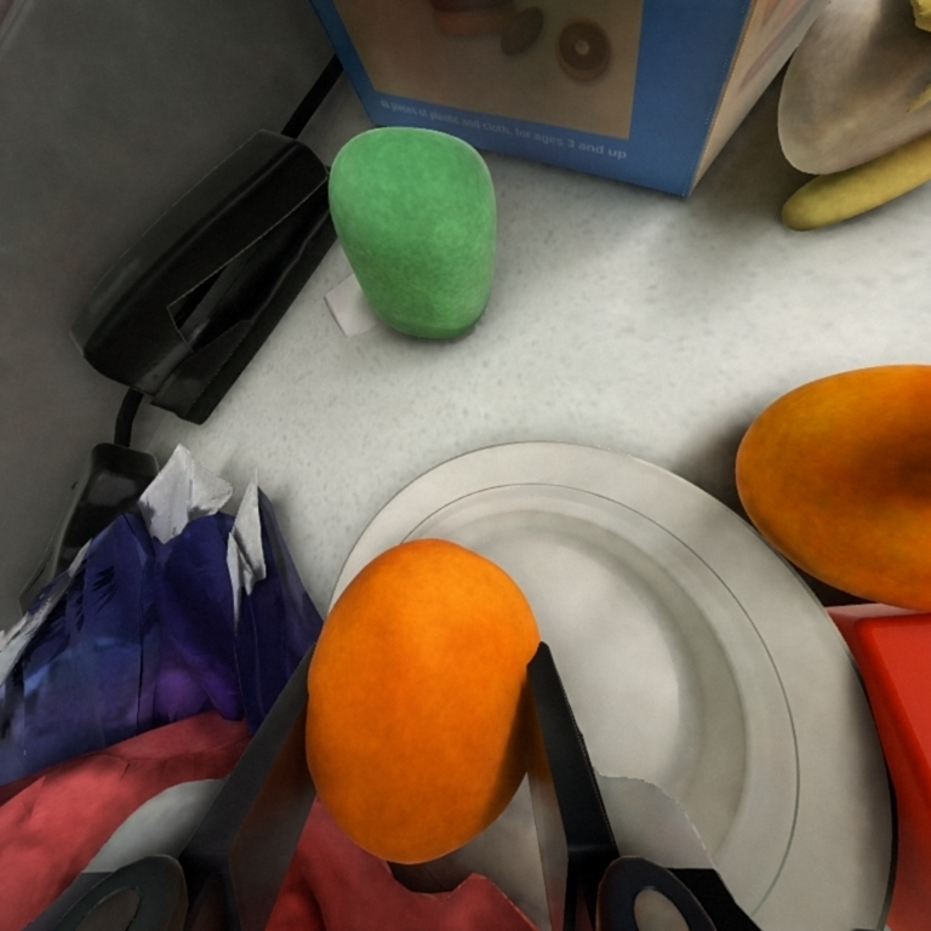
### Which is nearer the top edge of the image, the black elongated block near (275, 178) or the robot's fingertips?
The black elongated block near (275, 178).

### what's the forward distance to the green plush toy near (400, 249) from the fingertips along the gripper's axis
Approximately 4.4 cm.

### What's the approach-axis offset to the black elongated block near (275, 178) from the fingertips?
Approximately 10.5 cm.

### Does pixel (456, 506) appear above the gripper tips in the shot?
Yes.

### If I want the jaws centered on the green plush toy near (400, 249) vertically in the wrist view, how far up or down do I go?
Up: 11.6 cm.

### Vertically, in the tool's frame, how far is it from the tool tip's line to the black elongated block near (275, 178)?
Up: 17.5 cm.

